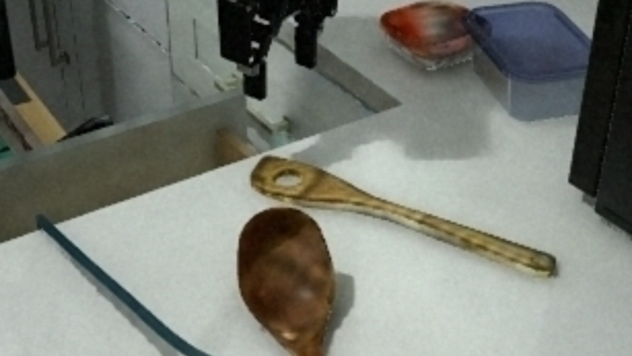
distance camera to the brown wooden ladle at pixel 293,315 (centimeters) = 88.8
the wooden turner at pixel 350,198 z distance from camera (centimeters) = 101.0
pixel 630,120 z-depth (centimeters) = 92.6
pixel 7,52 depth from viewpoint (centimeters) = 154.4
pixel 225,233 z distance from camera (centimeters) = 98.3
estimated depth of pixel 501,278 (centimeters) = 93.5
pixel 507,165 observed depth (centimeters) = 107.6
